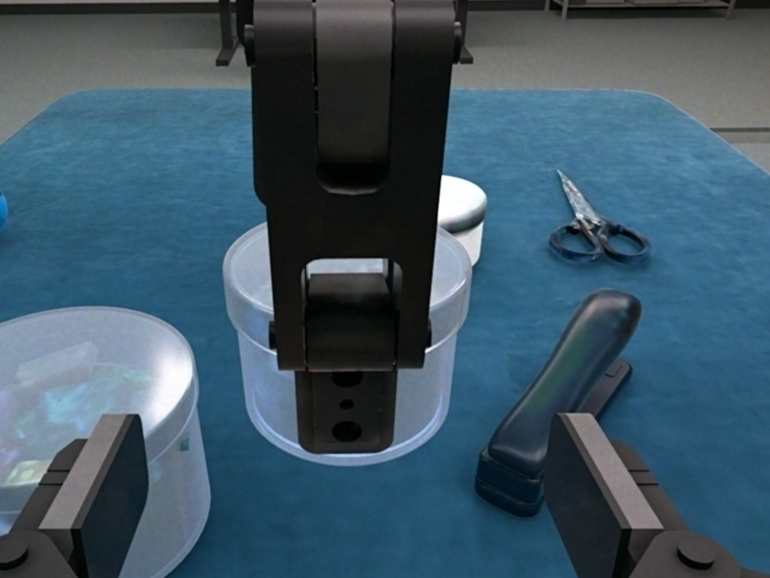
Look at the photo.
To aim directly at the black stapler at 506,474, the end effector must shift, in its own camera frame, down.
Measured along the approach axis, the fingertips are short of the black stapler by 3.9 inches.
The approach-axis offset between the TCP and the scissors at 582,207 is 15.0 inches.
The left-right offset of the scissors with respect to the end effector is 7.2 inches right.
In the photo, the surface at 632,299 is found to the right of the gripper.
With respect to the fingers, the black stapler is located on the right.
From the hand's current position, the surface at 609,408 is to the right.
